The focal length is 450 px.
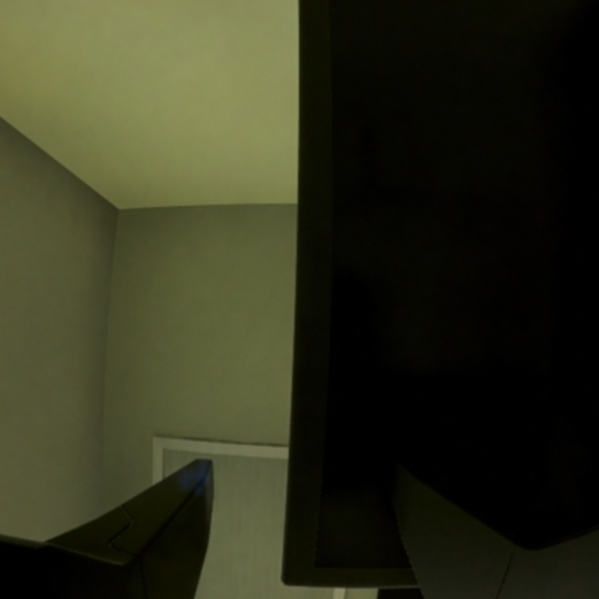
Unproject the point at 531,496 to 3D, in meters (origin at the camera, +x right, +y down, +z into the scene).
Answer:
(0.066, 0.053, 0.106)

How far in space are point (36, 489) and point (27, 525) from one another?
0.558 feet

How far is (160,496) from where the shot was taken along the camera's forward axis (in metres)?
0.073

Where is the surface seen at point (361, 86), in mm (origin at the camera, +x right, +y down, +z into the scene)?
(18, -58, 113)

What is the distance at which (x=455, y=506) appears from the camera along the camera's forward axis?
2.85 inches

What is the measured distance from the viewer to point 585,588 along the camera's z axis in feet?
0.130

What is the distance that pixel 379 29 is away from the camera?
0.114 m

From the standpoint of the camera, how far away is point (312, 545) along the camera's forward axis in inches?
4.22

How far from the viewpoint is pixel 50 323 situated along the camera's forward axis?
1733 millimetres

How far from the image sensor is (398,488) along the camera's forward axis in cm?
9.9

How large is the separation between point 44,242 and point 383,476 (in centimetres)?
193.7

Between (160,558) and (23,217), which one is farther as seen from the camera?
(23,217)

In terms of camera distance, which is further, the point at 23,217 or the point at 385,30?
the point at 23,217

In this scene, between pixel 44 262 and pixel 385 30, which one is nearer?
pixel 385 30

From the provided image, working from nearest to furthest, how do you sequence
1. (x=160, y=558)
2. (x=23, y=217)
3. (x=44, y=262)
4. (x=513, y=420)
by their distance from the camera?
(x=160, y=558)
(x=513, y=420)
(x=23, y=217)
(x=44, y=262)

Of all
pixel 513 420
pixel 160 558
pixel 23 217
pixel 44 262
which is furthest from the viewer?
pixel 44 262

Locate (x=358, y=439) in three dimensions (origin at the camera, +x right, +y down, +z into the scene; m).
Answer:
(0.015, 0.035, 0.108)

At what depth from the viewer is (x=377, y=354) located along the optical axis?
109 mm

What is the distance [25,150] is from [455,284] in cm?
187.9

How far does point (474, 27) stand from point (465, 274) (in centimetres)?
7.7

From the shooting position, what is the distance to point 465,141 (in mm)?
111

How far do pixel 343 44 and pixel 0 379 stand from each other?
5.660 feet
